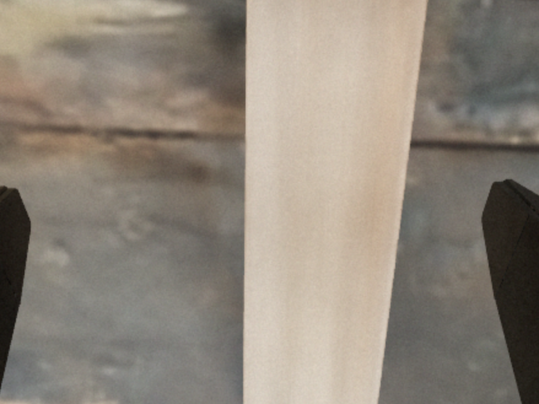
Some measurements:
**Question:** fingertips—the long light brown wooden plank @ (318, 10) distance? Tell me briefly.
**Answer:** About 28 millimeters straight-line.

